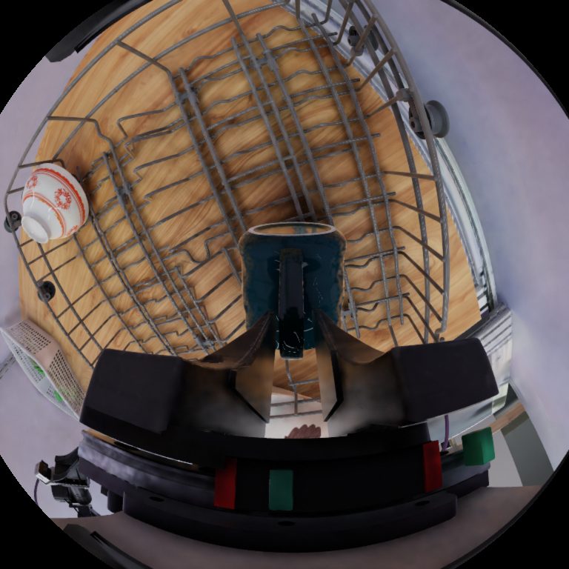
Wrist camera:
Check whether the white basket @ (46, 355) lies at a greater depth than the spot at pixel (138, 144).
yes
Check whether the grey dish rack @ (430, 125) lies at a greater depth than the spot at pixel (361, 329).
no
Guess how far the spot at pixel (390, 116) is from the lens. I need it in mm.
166 millimeters
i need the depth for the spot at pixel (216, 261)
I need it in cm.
25 centimeters
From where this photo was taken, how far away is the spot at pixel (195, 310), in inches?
11 inches
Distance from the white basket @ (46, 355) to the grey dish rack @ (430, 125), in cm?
78 centimeters
